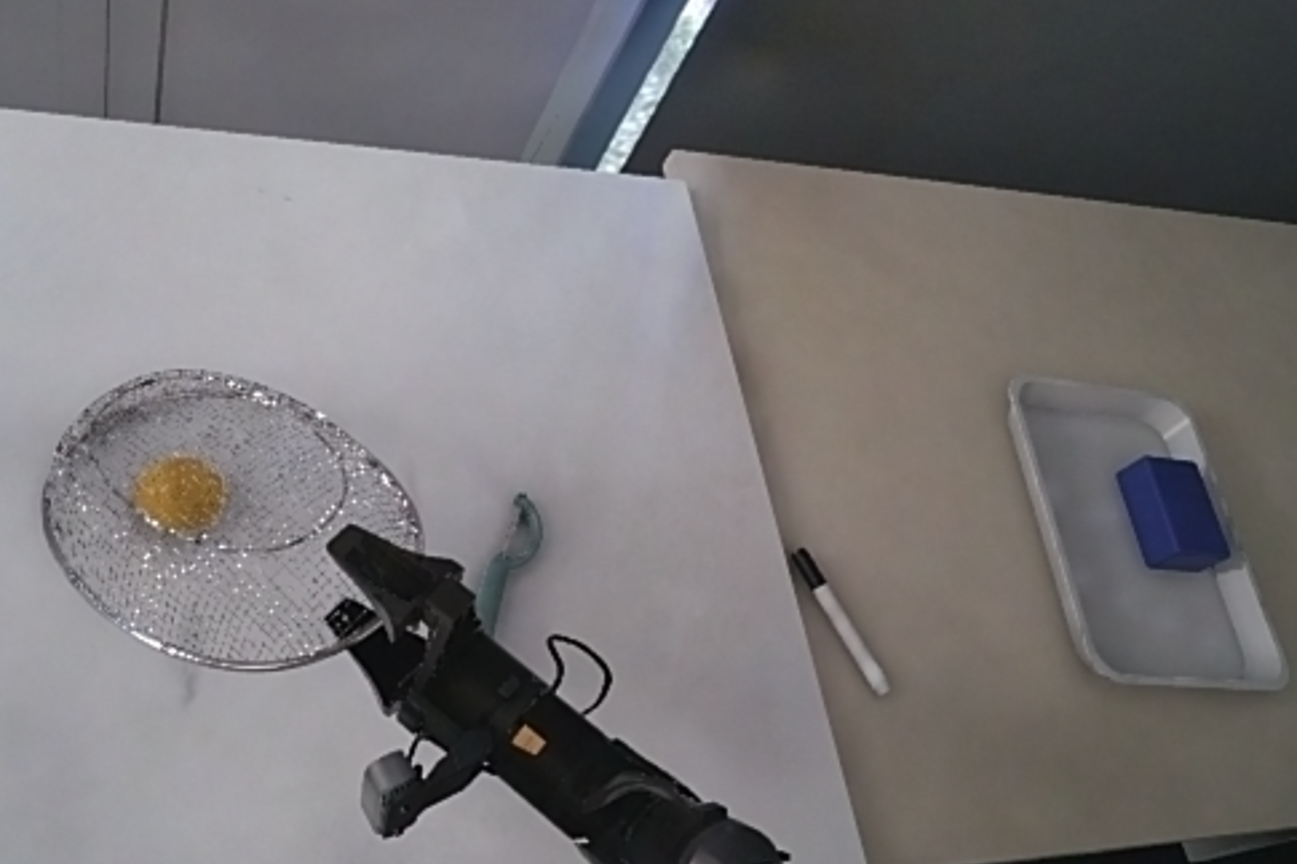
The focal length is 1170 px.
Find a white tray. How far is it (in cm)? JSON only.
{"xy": [1153, 632], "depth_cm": 114.6}
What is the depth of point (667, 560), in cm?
100.1
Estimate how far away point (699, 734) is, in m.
0.933
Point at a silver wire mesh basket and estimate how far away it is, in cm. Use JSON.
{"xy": [233, 667], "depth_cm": 71.7}
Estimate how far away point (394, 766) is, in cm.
62.1
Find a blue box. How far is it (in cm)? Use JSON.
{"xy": [1164, 530], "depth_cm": 116.4}
